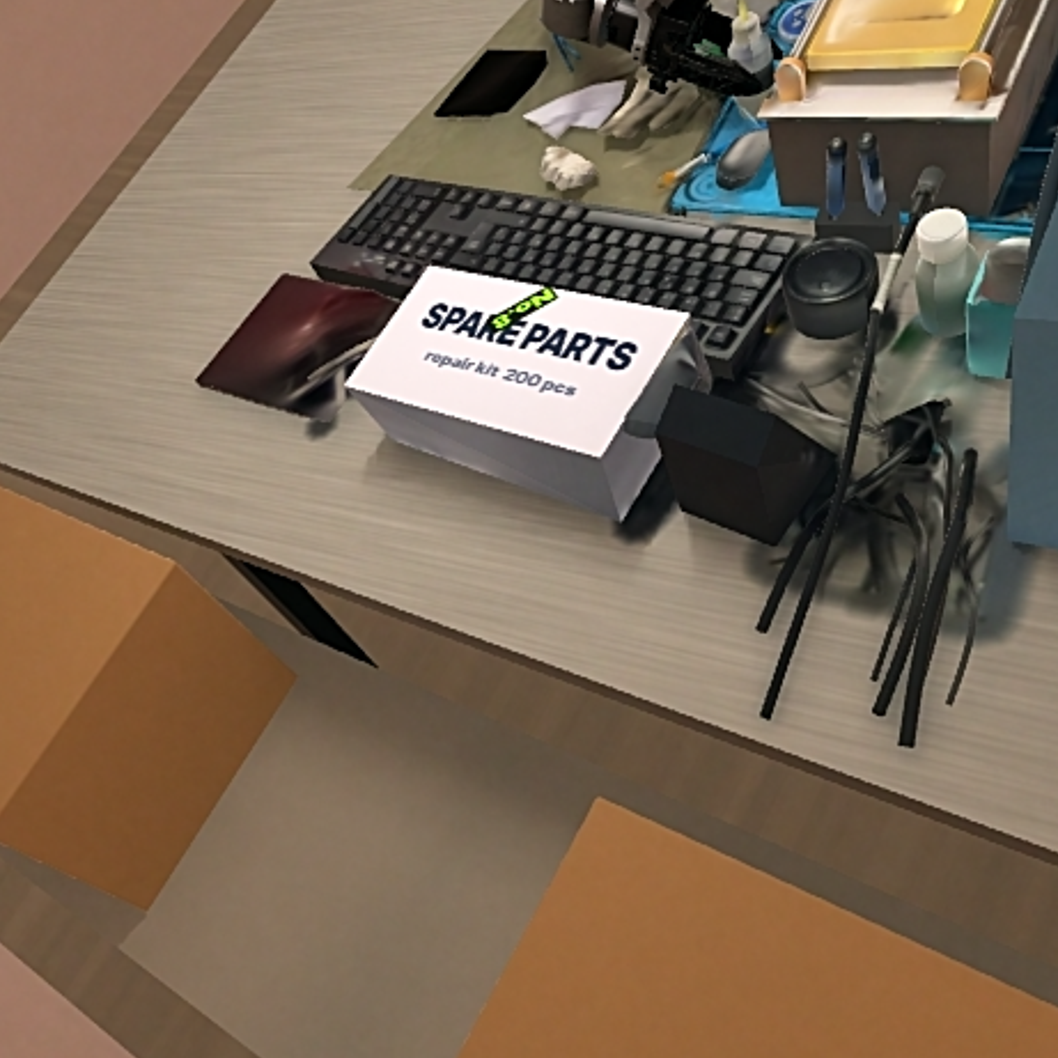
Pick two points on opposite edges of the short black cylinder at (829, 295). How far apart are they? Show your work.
Actual size ~ 7.4 cm
Endpoints: (829, 239), (829, 339)
Size in pixels = 339 - 239 = 100 px
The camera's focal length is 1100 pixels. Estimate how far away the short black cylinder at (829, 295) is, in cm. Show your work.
Depth = focal length * actual size / size in pixels = 1100 * 7.4 / 100 = 81.4 cm
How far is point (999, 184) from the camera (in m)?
0.81
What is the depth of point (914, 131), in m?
0.78
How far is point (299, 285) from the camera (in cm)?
107.4
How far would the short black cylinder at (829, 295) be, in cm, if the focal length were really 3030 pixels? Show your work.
Depth = focal length * actual size / size in pixels = 3030 * 7.4 / 100 = 224.2 cm
